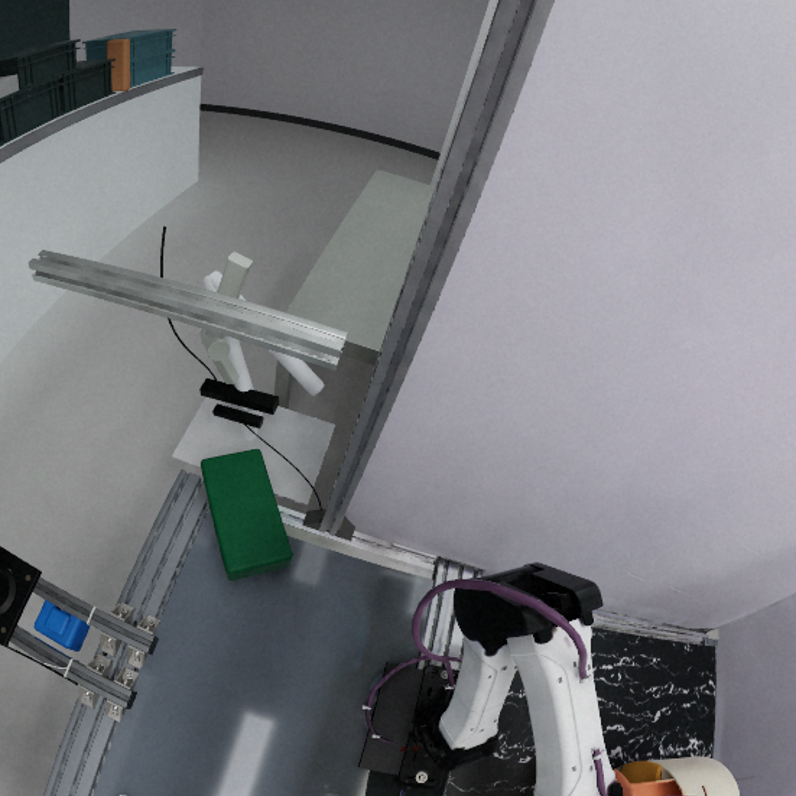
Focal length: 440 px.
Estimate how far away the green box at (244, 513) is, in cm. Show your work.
Actual size ~ 10.9 cm
Edges: (212, 521), (277, 505)
Apparent size = sqrt((277 - 212)**2 + (521 - 505)**2) = 67 px
Depth = focal length * actual size / apparent size = 440 * 10.9 / 67 = 71.6 cm
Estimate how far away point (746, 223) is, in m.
0.218
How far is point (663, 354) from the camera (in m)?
0.339
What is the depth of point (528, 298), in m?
0.347
